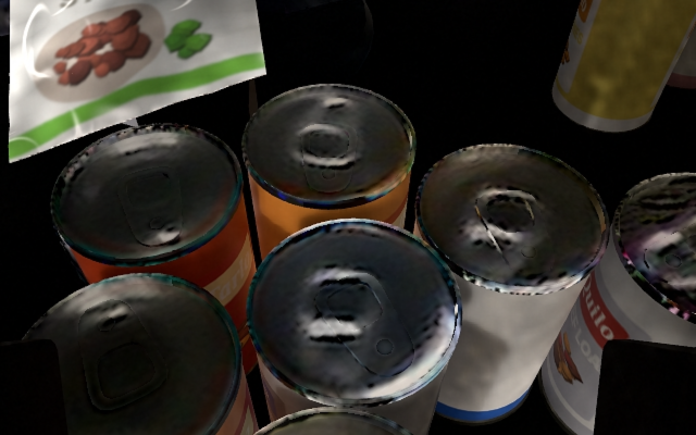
Input: distance from camera to pixel (306, 377) (cm)? Return JSON.
Output: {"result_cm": 14.6}
Input: please estimate depth for pixel (244, 44)
(Unit: cm) Return JSON.
Output: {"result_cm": 22.3}
Input: Does pixel (547, 399) appear deeper in the image than the can at (339, 337)? Return JSON.
Output: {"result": true}
Input: From where the camera sits, does pixel (399, 409) lie nearer than pixel (228, 69)? Return JSON.
Output: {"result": true}
Input: What's the camera's distance to pixel (334, 239) (cm)? Return JSON.
Output: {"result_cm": 17.2}
Input: How far is pixel (274, 396) from where the picture was taken (cm)? Return JSON.
Output: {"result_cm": 16.1}
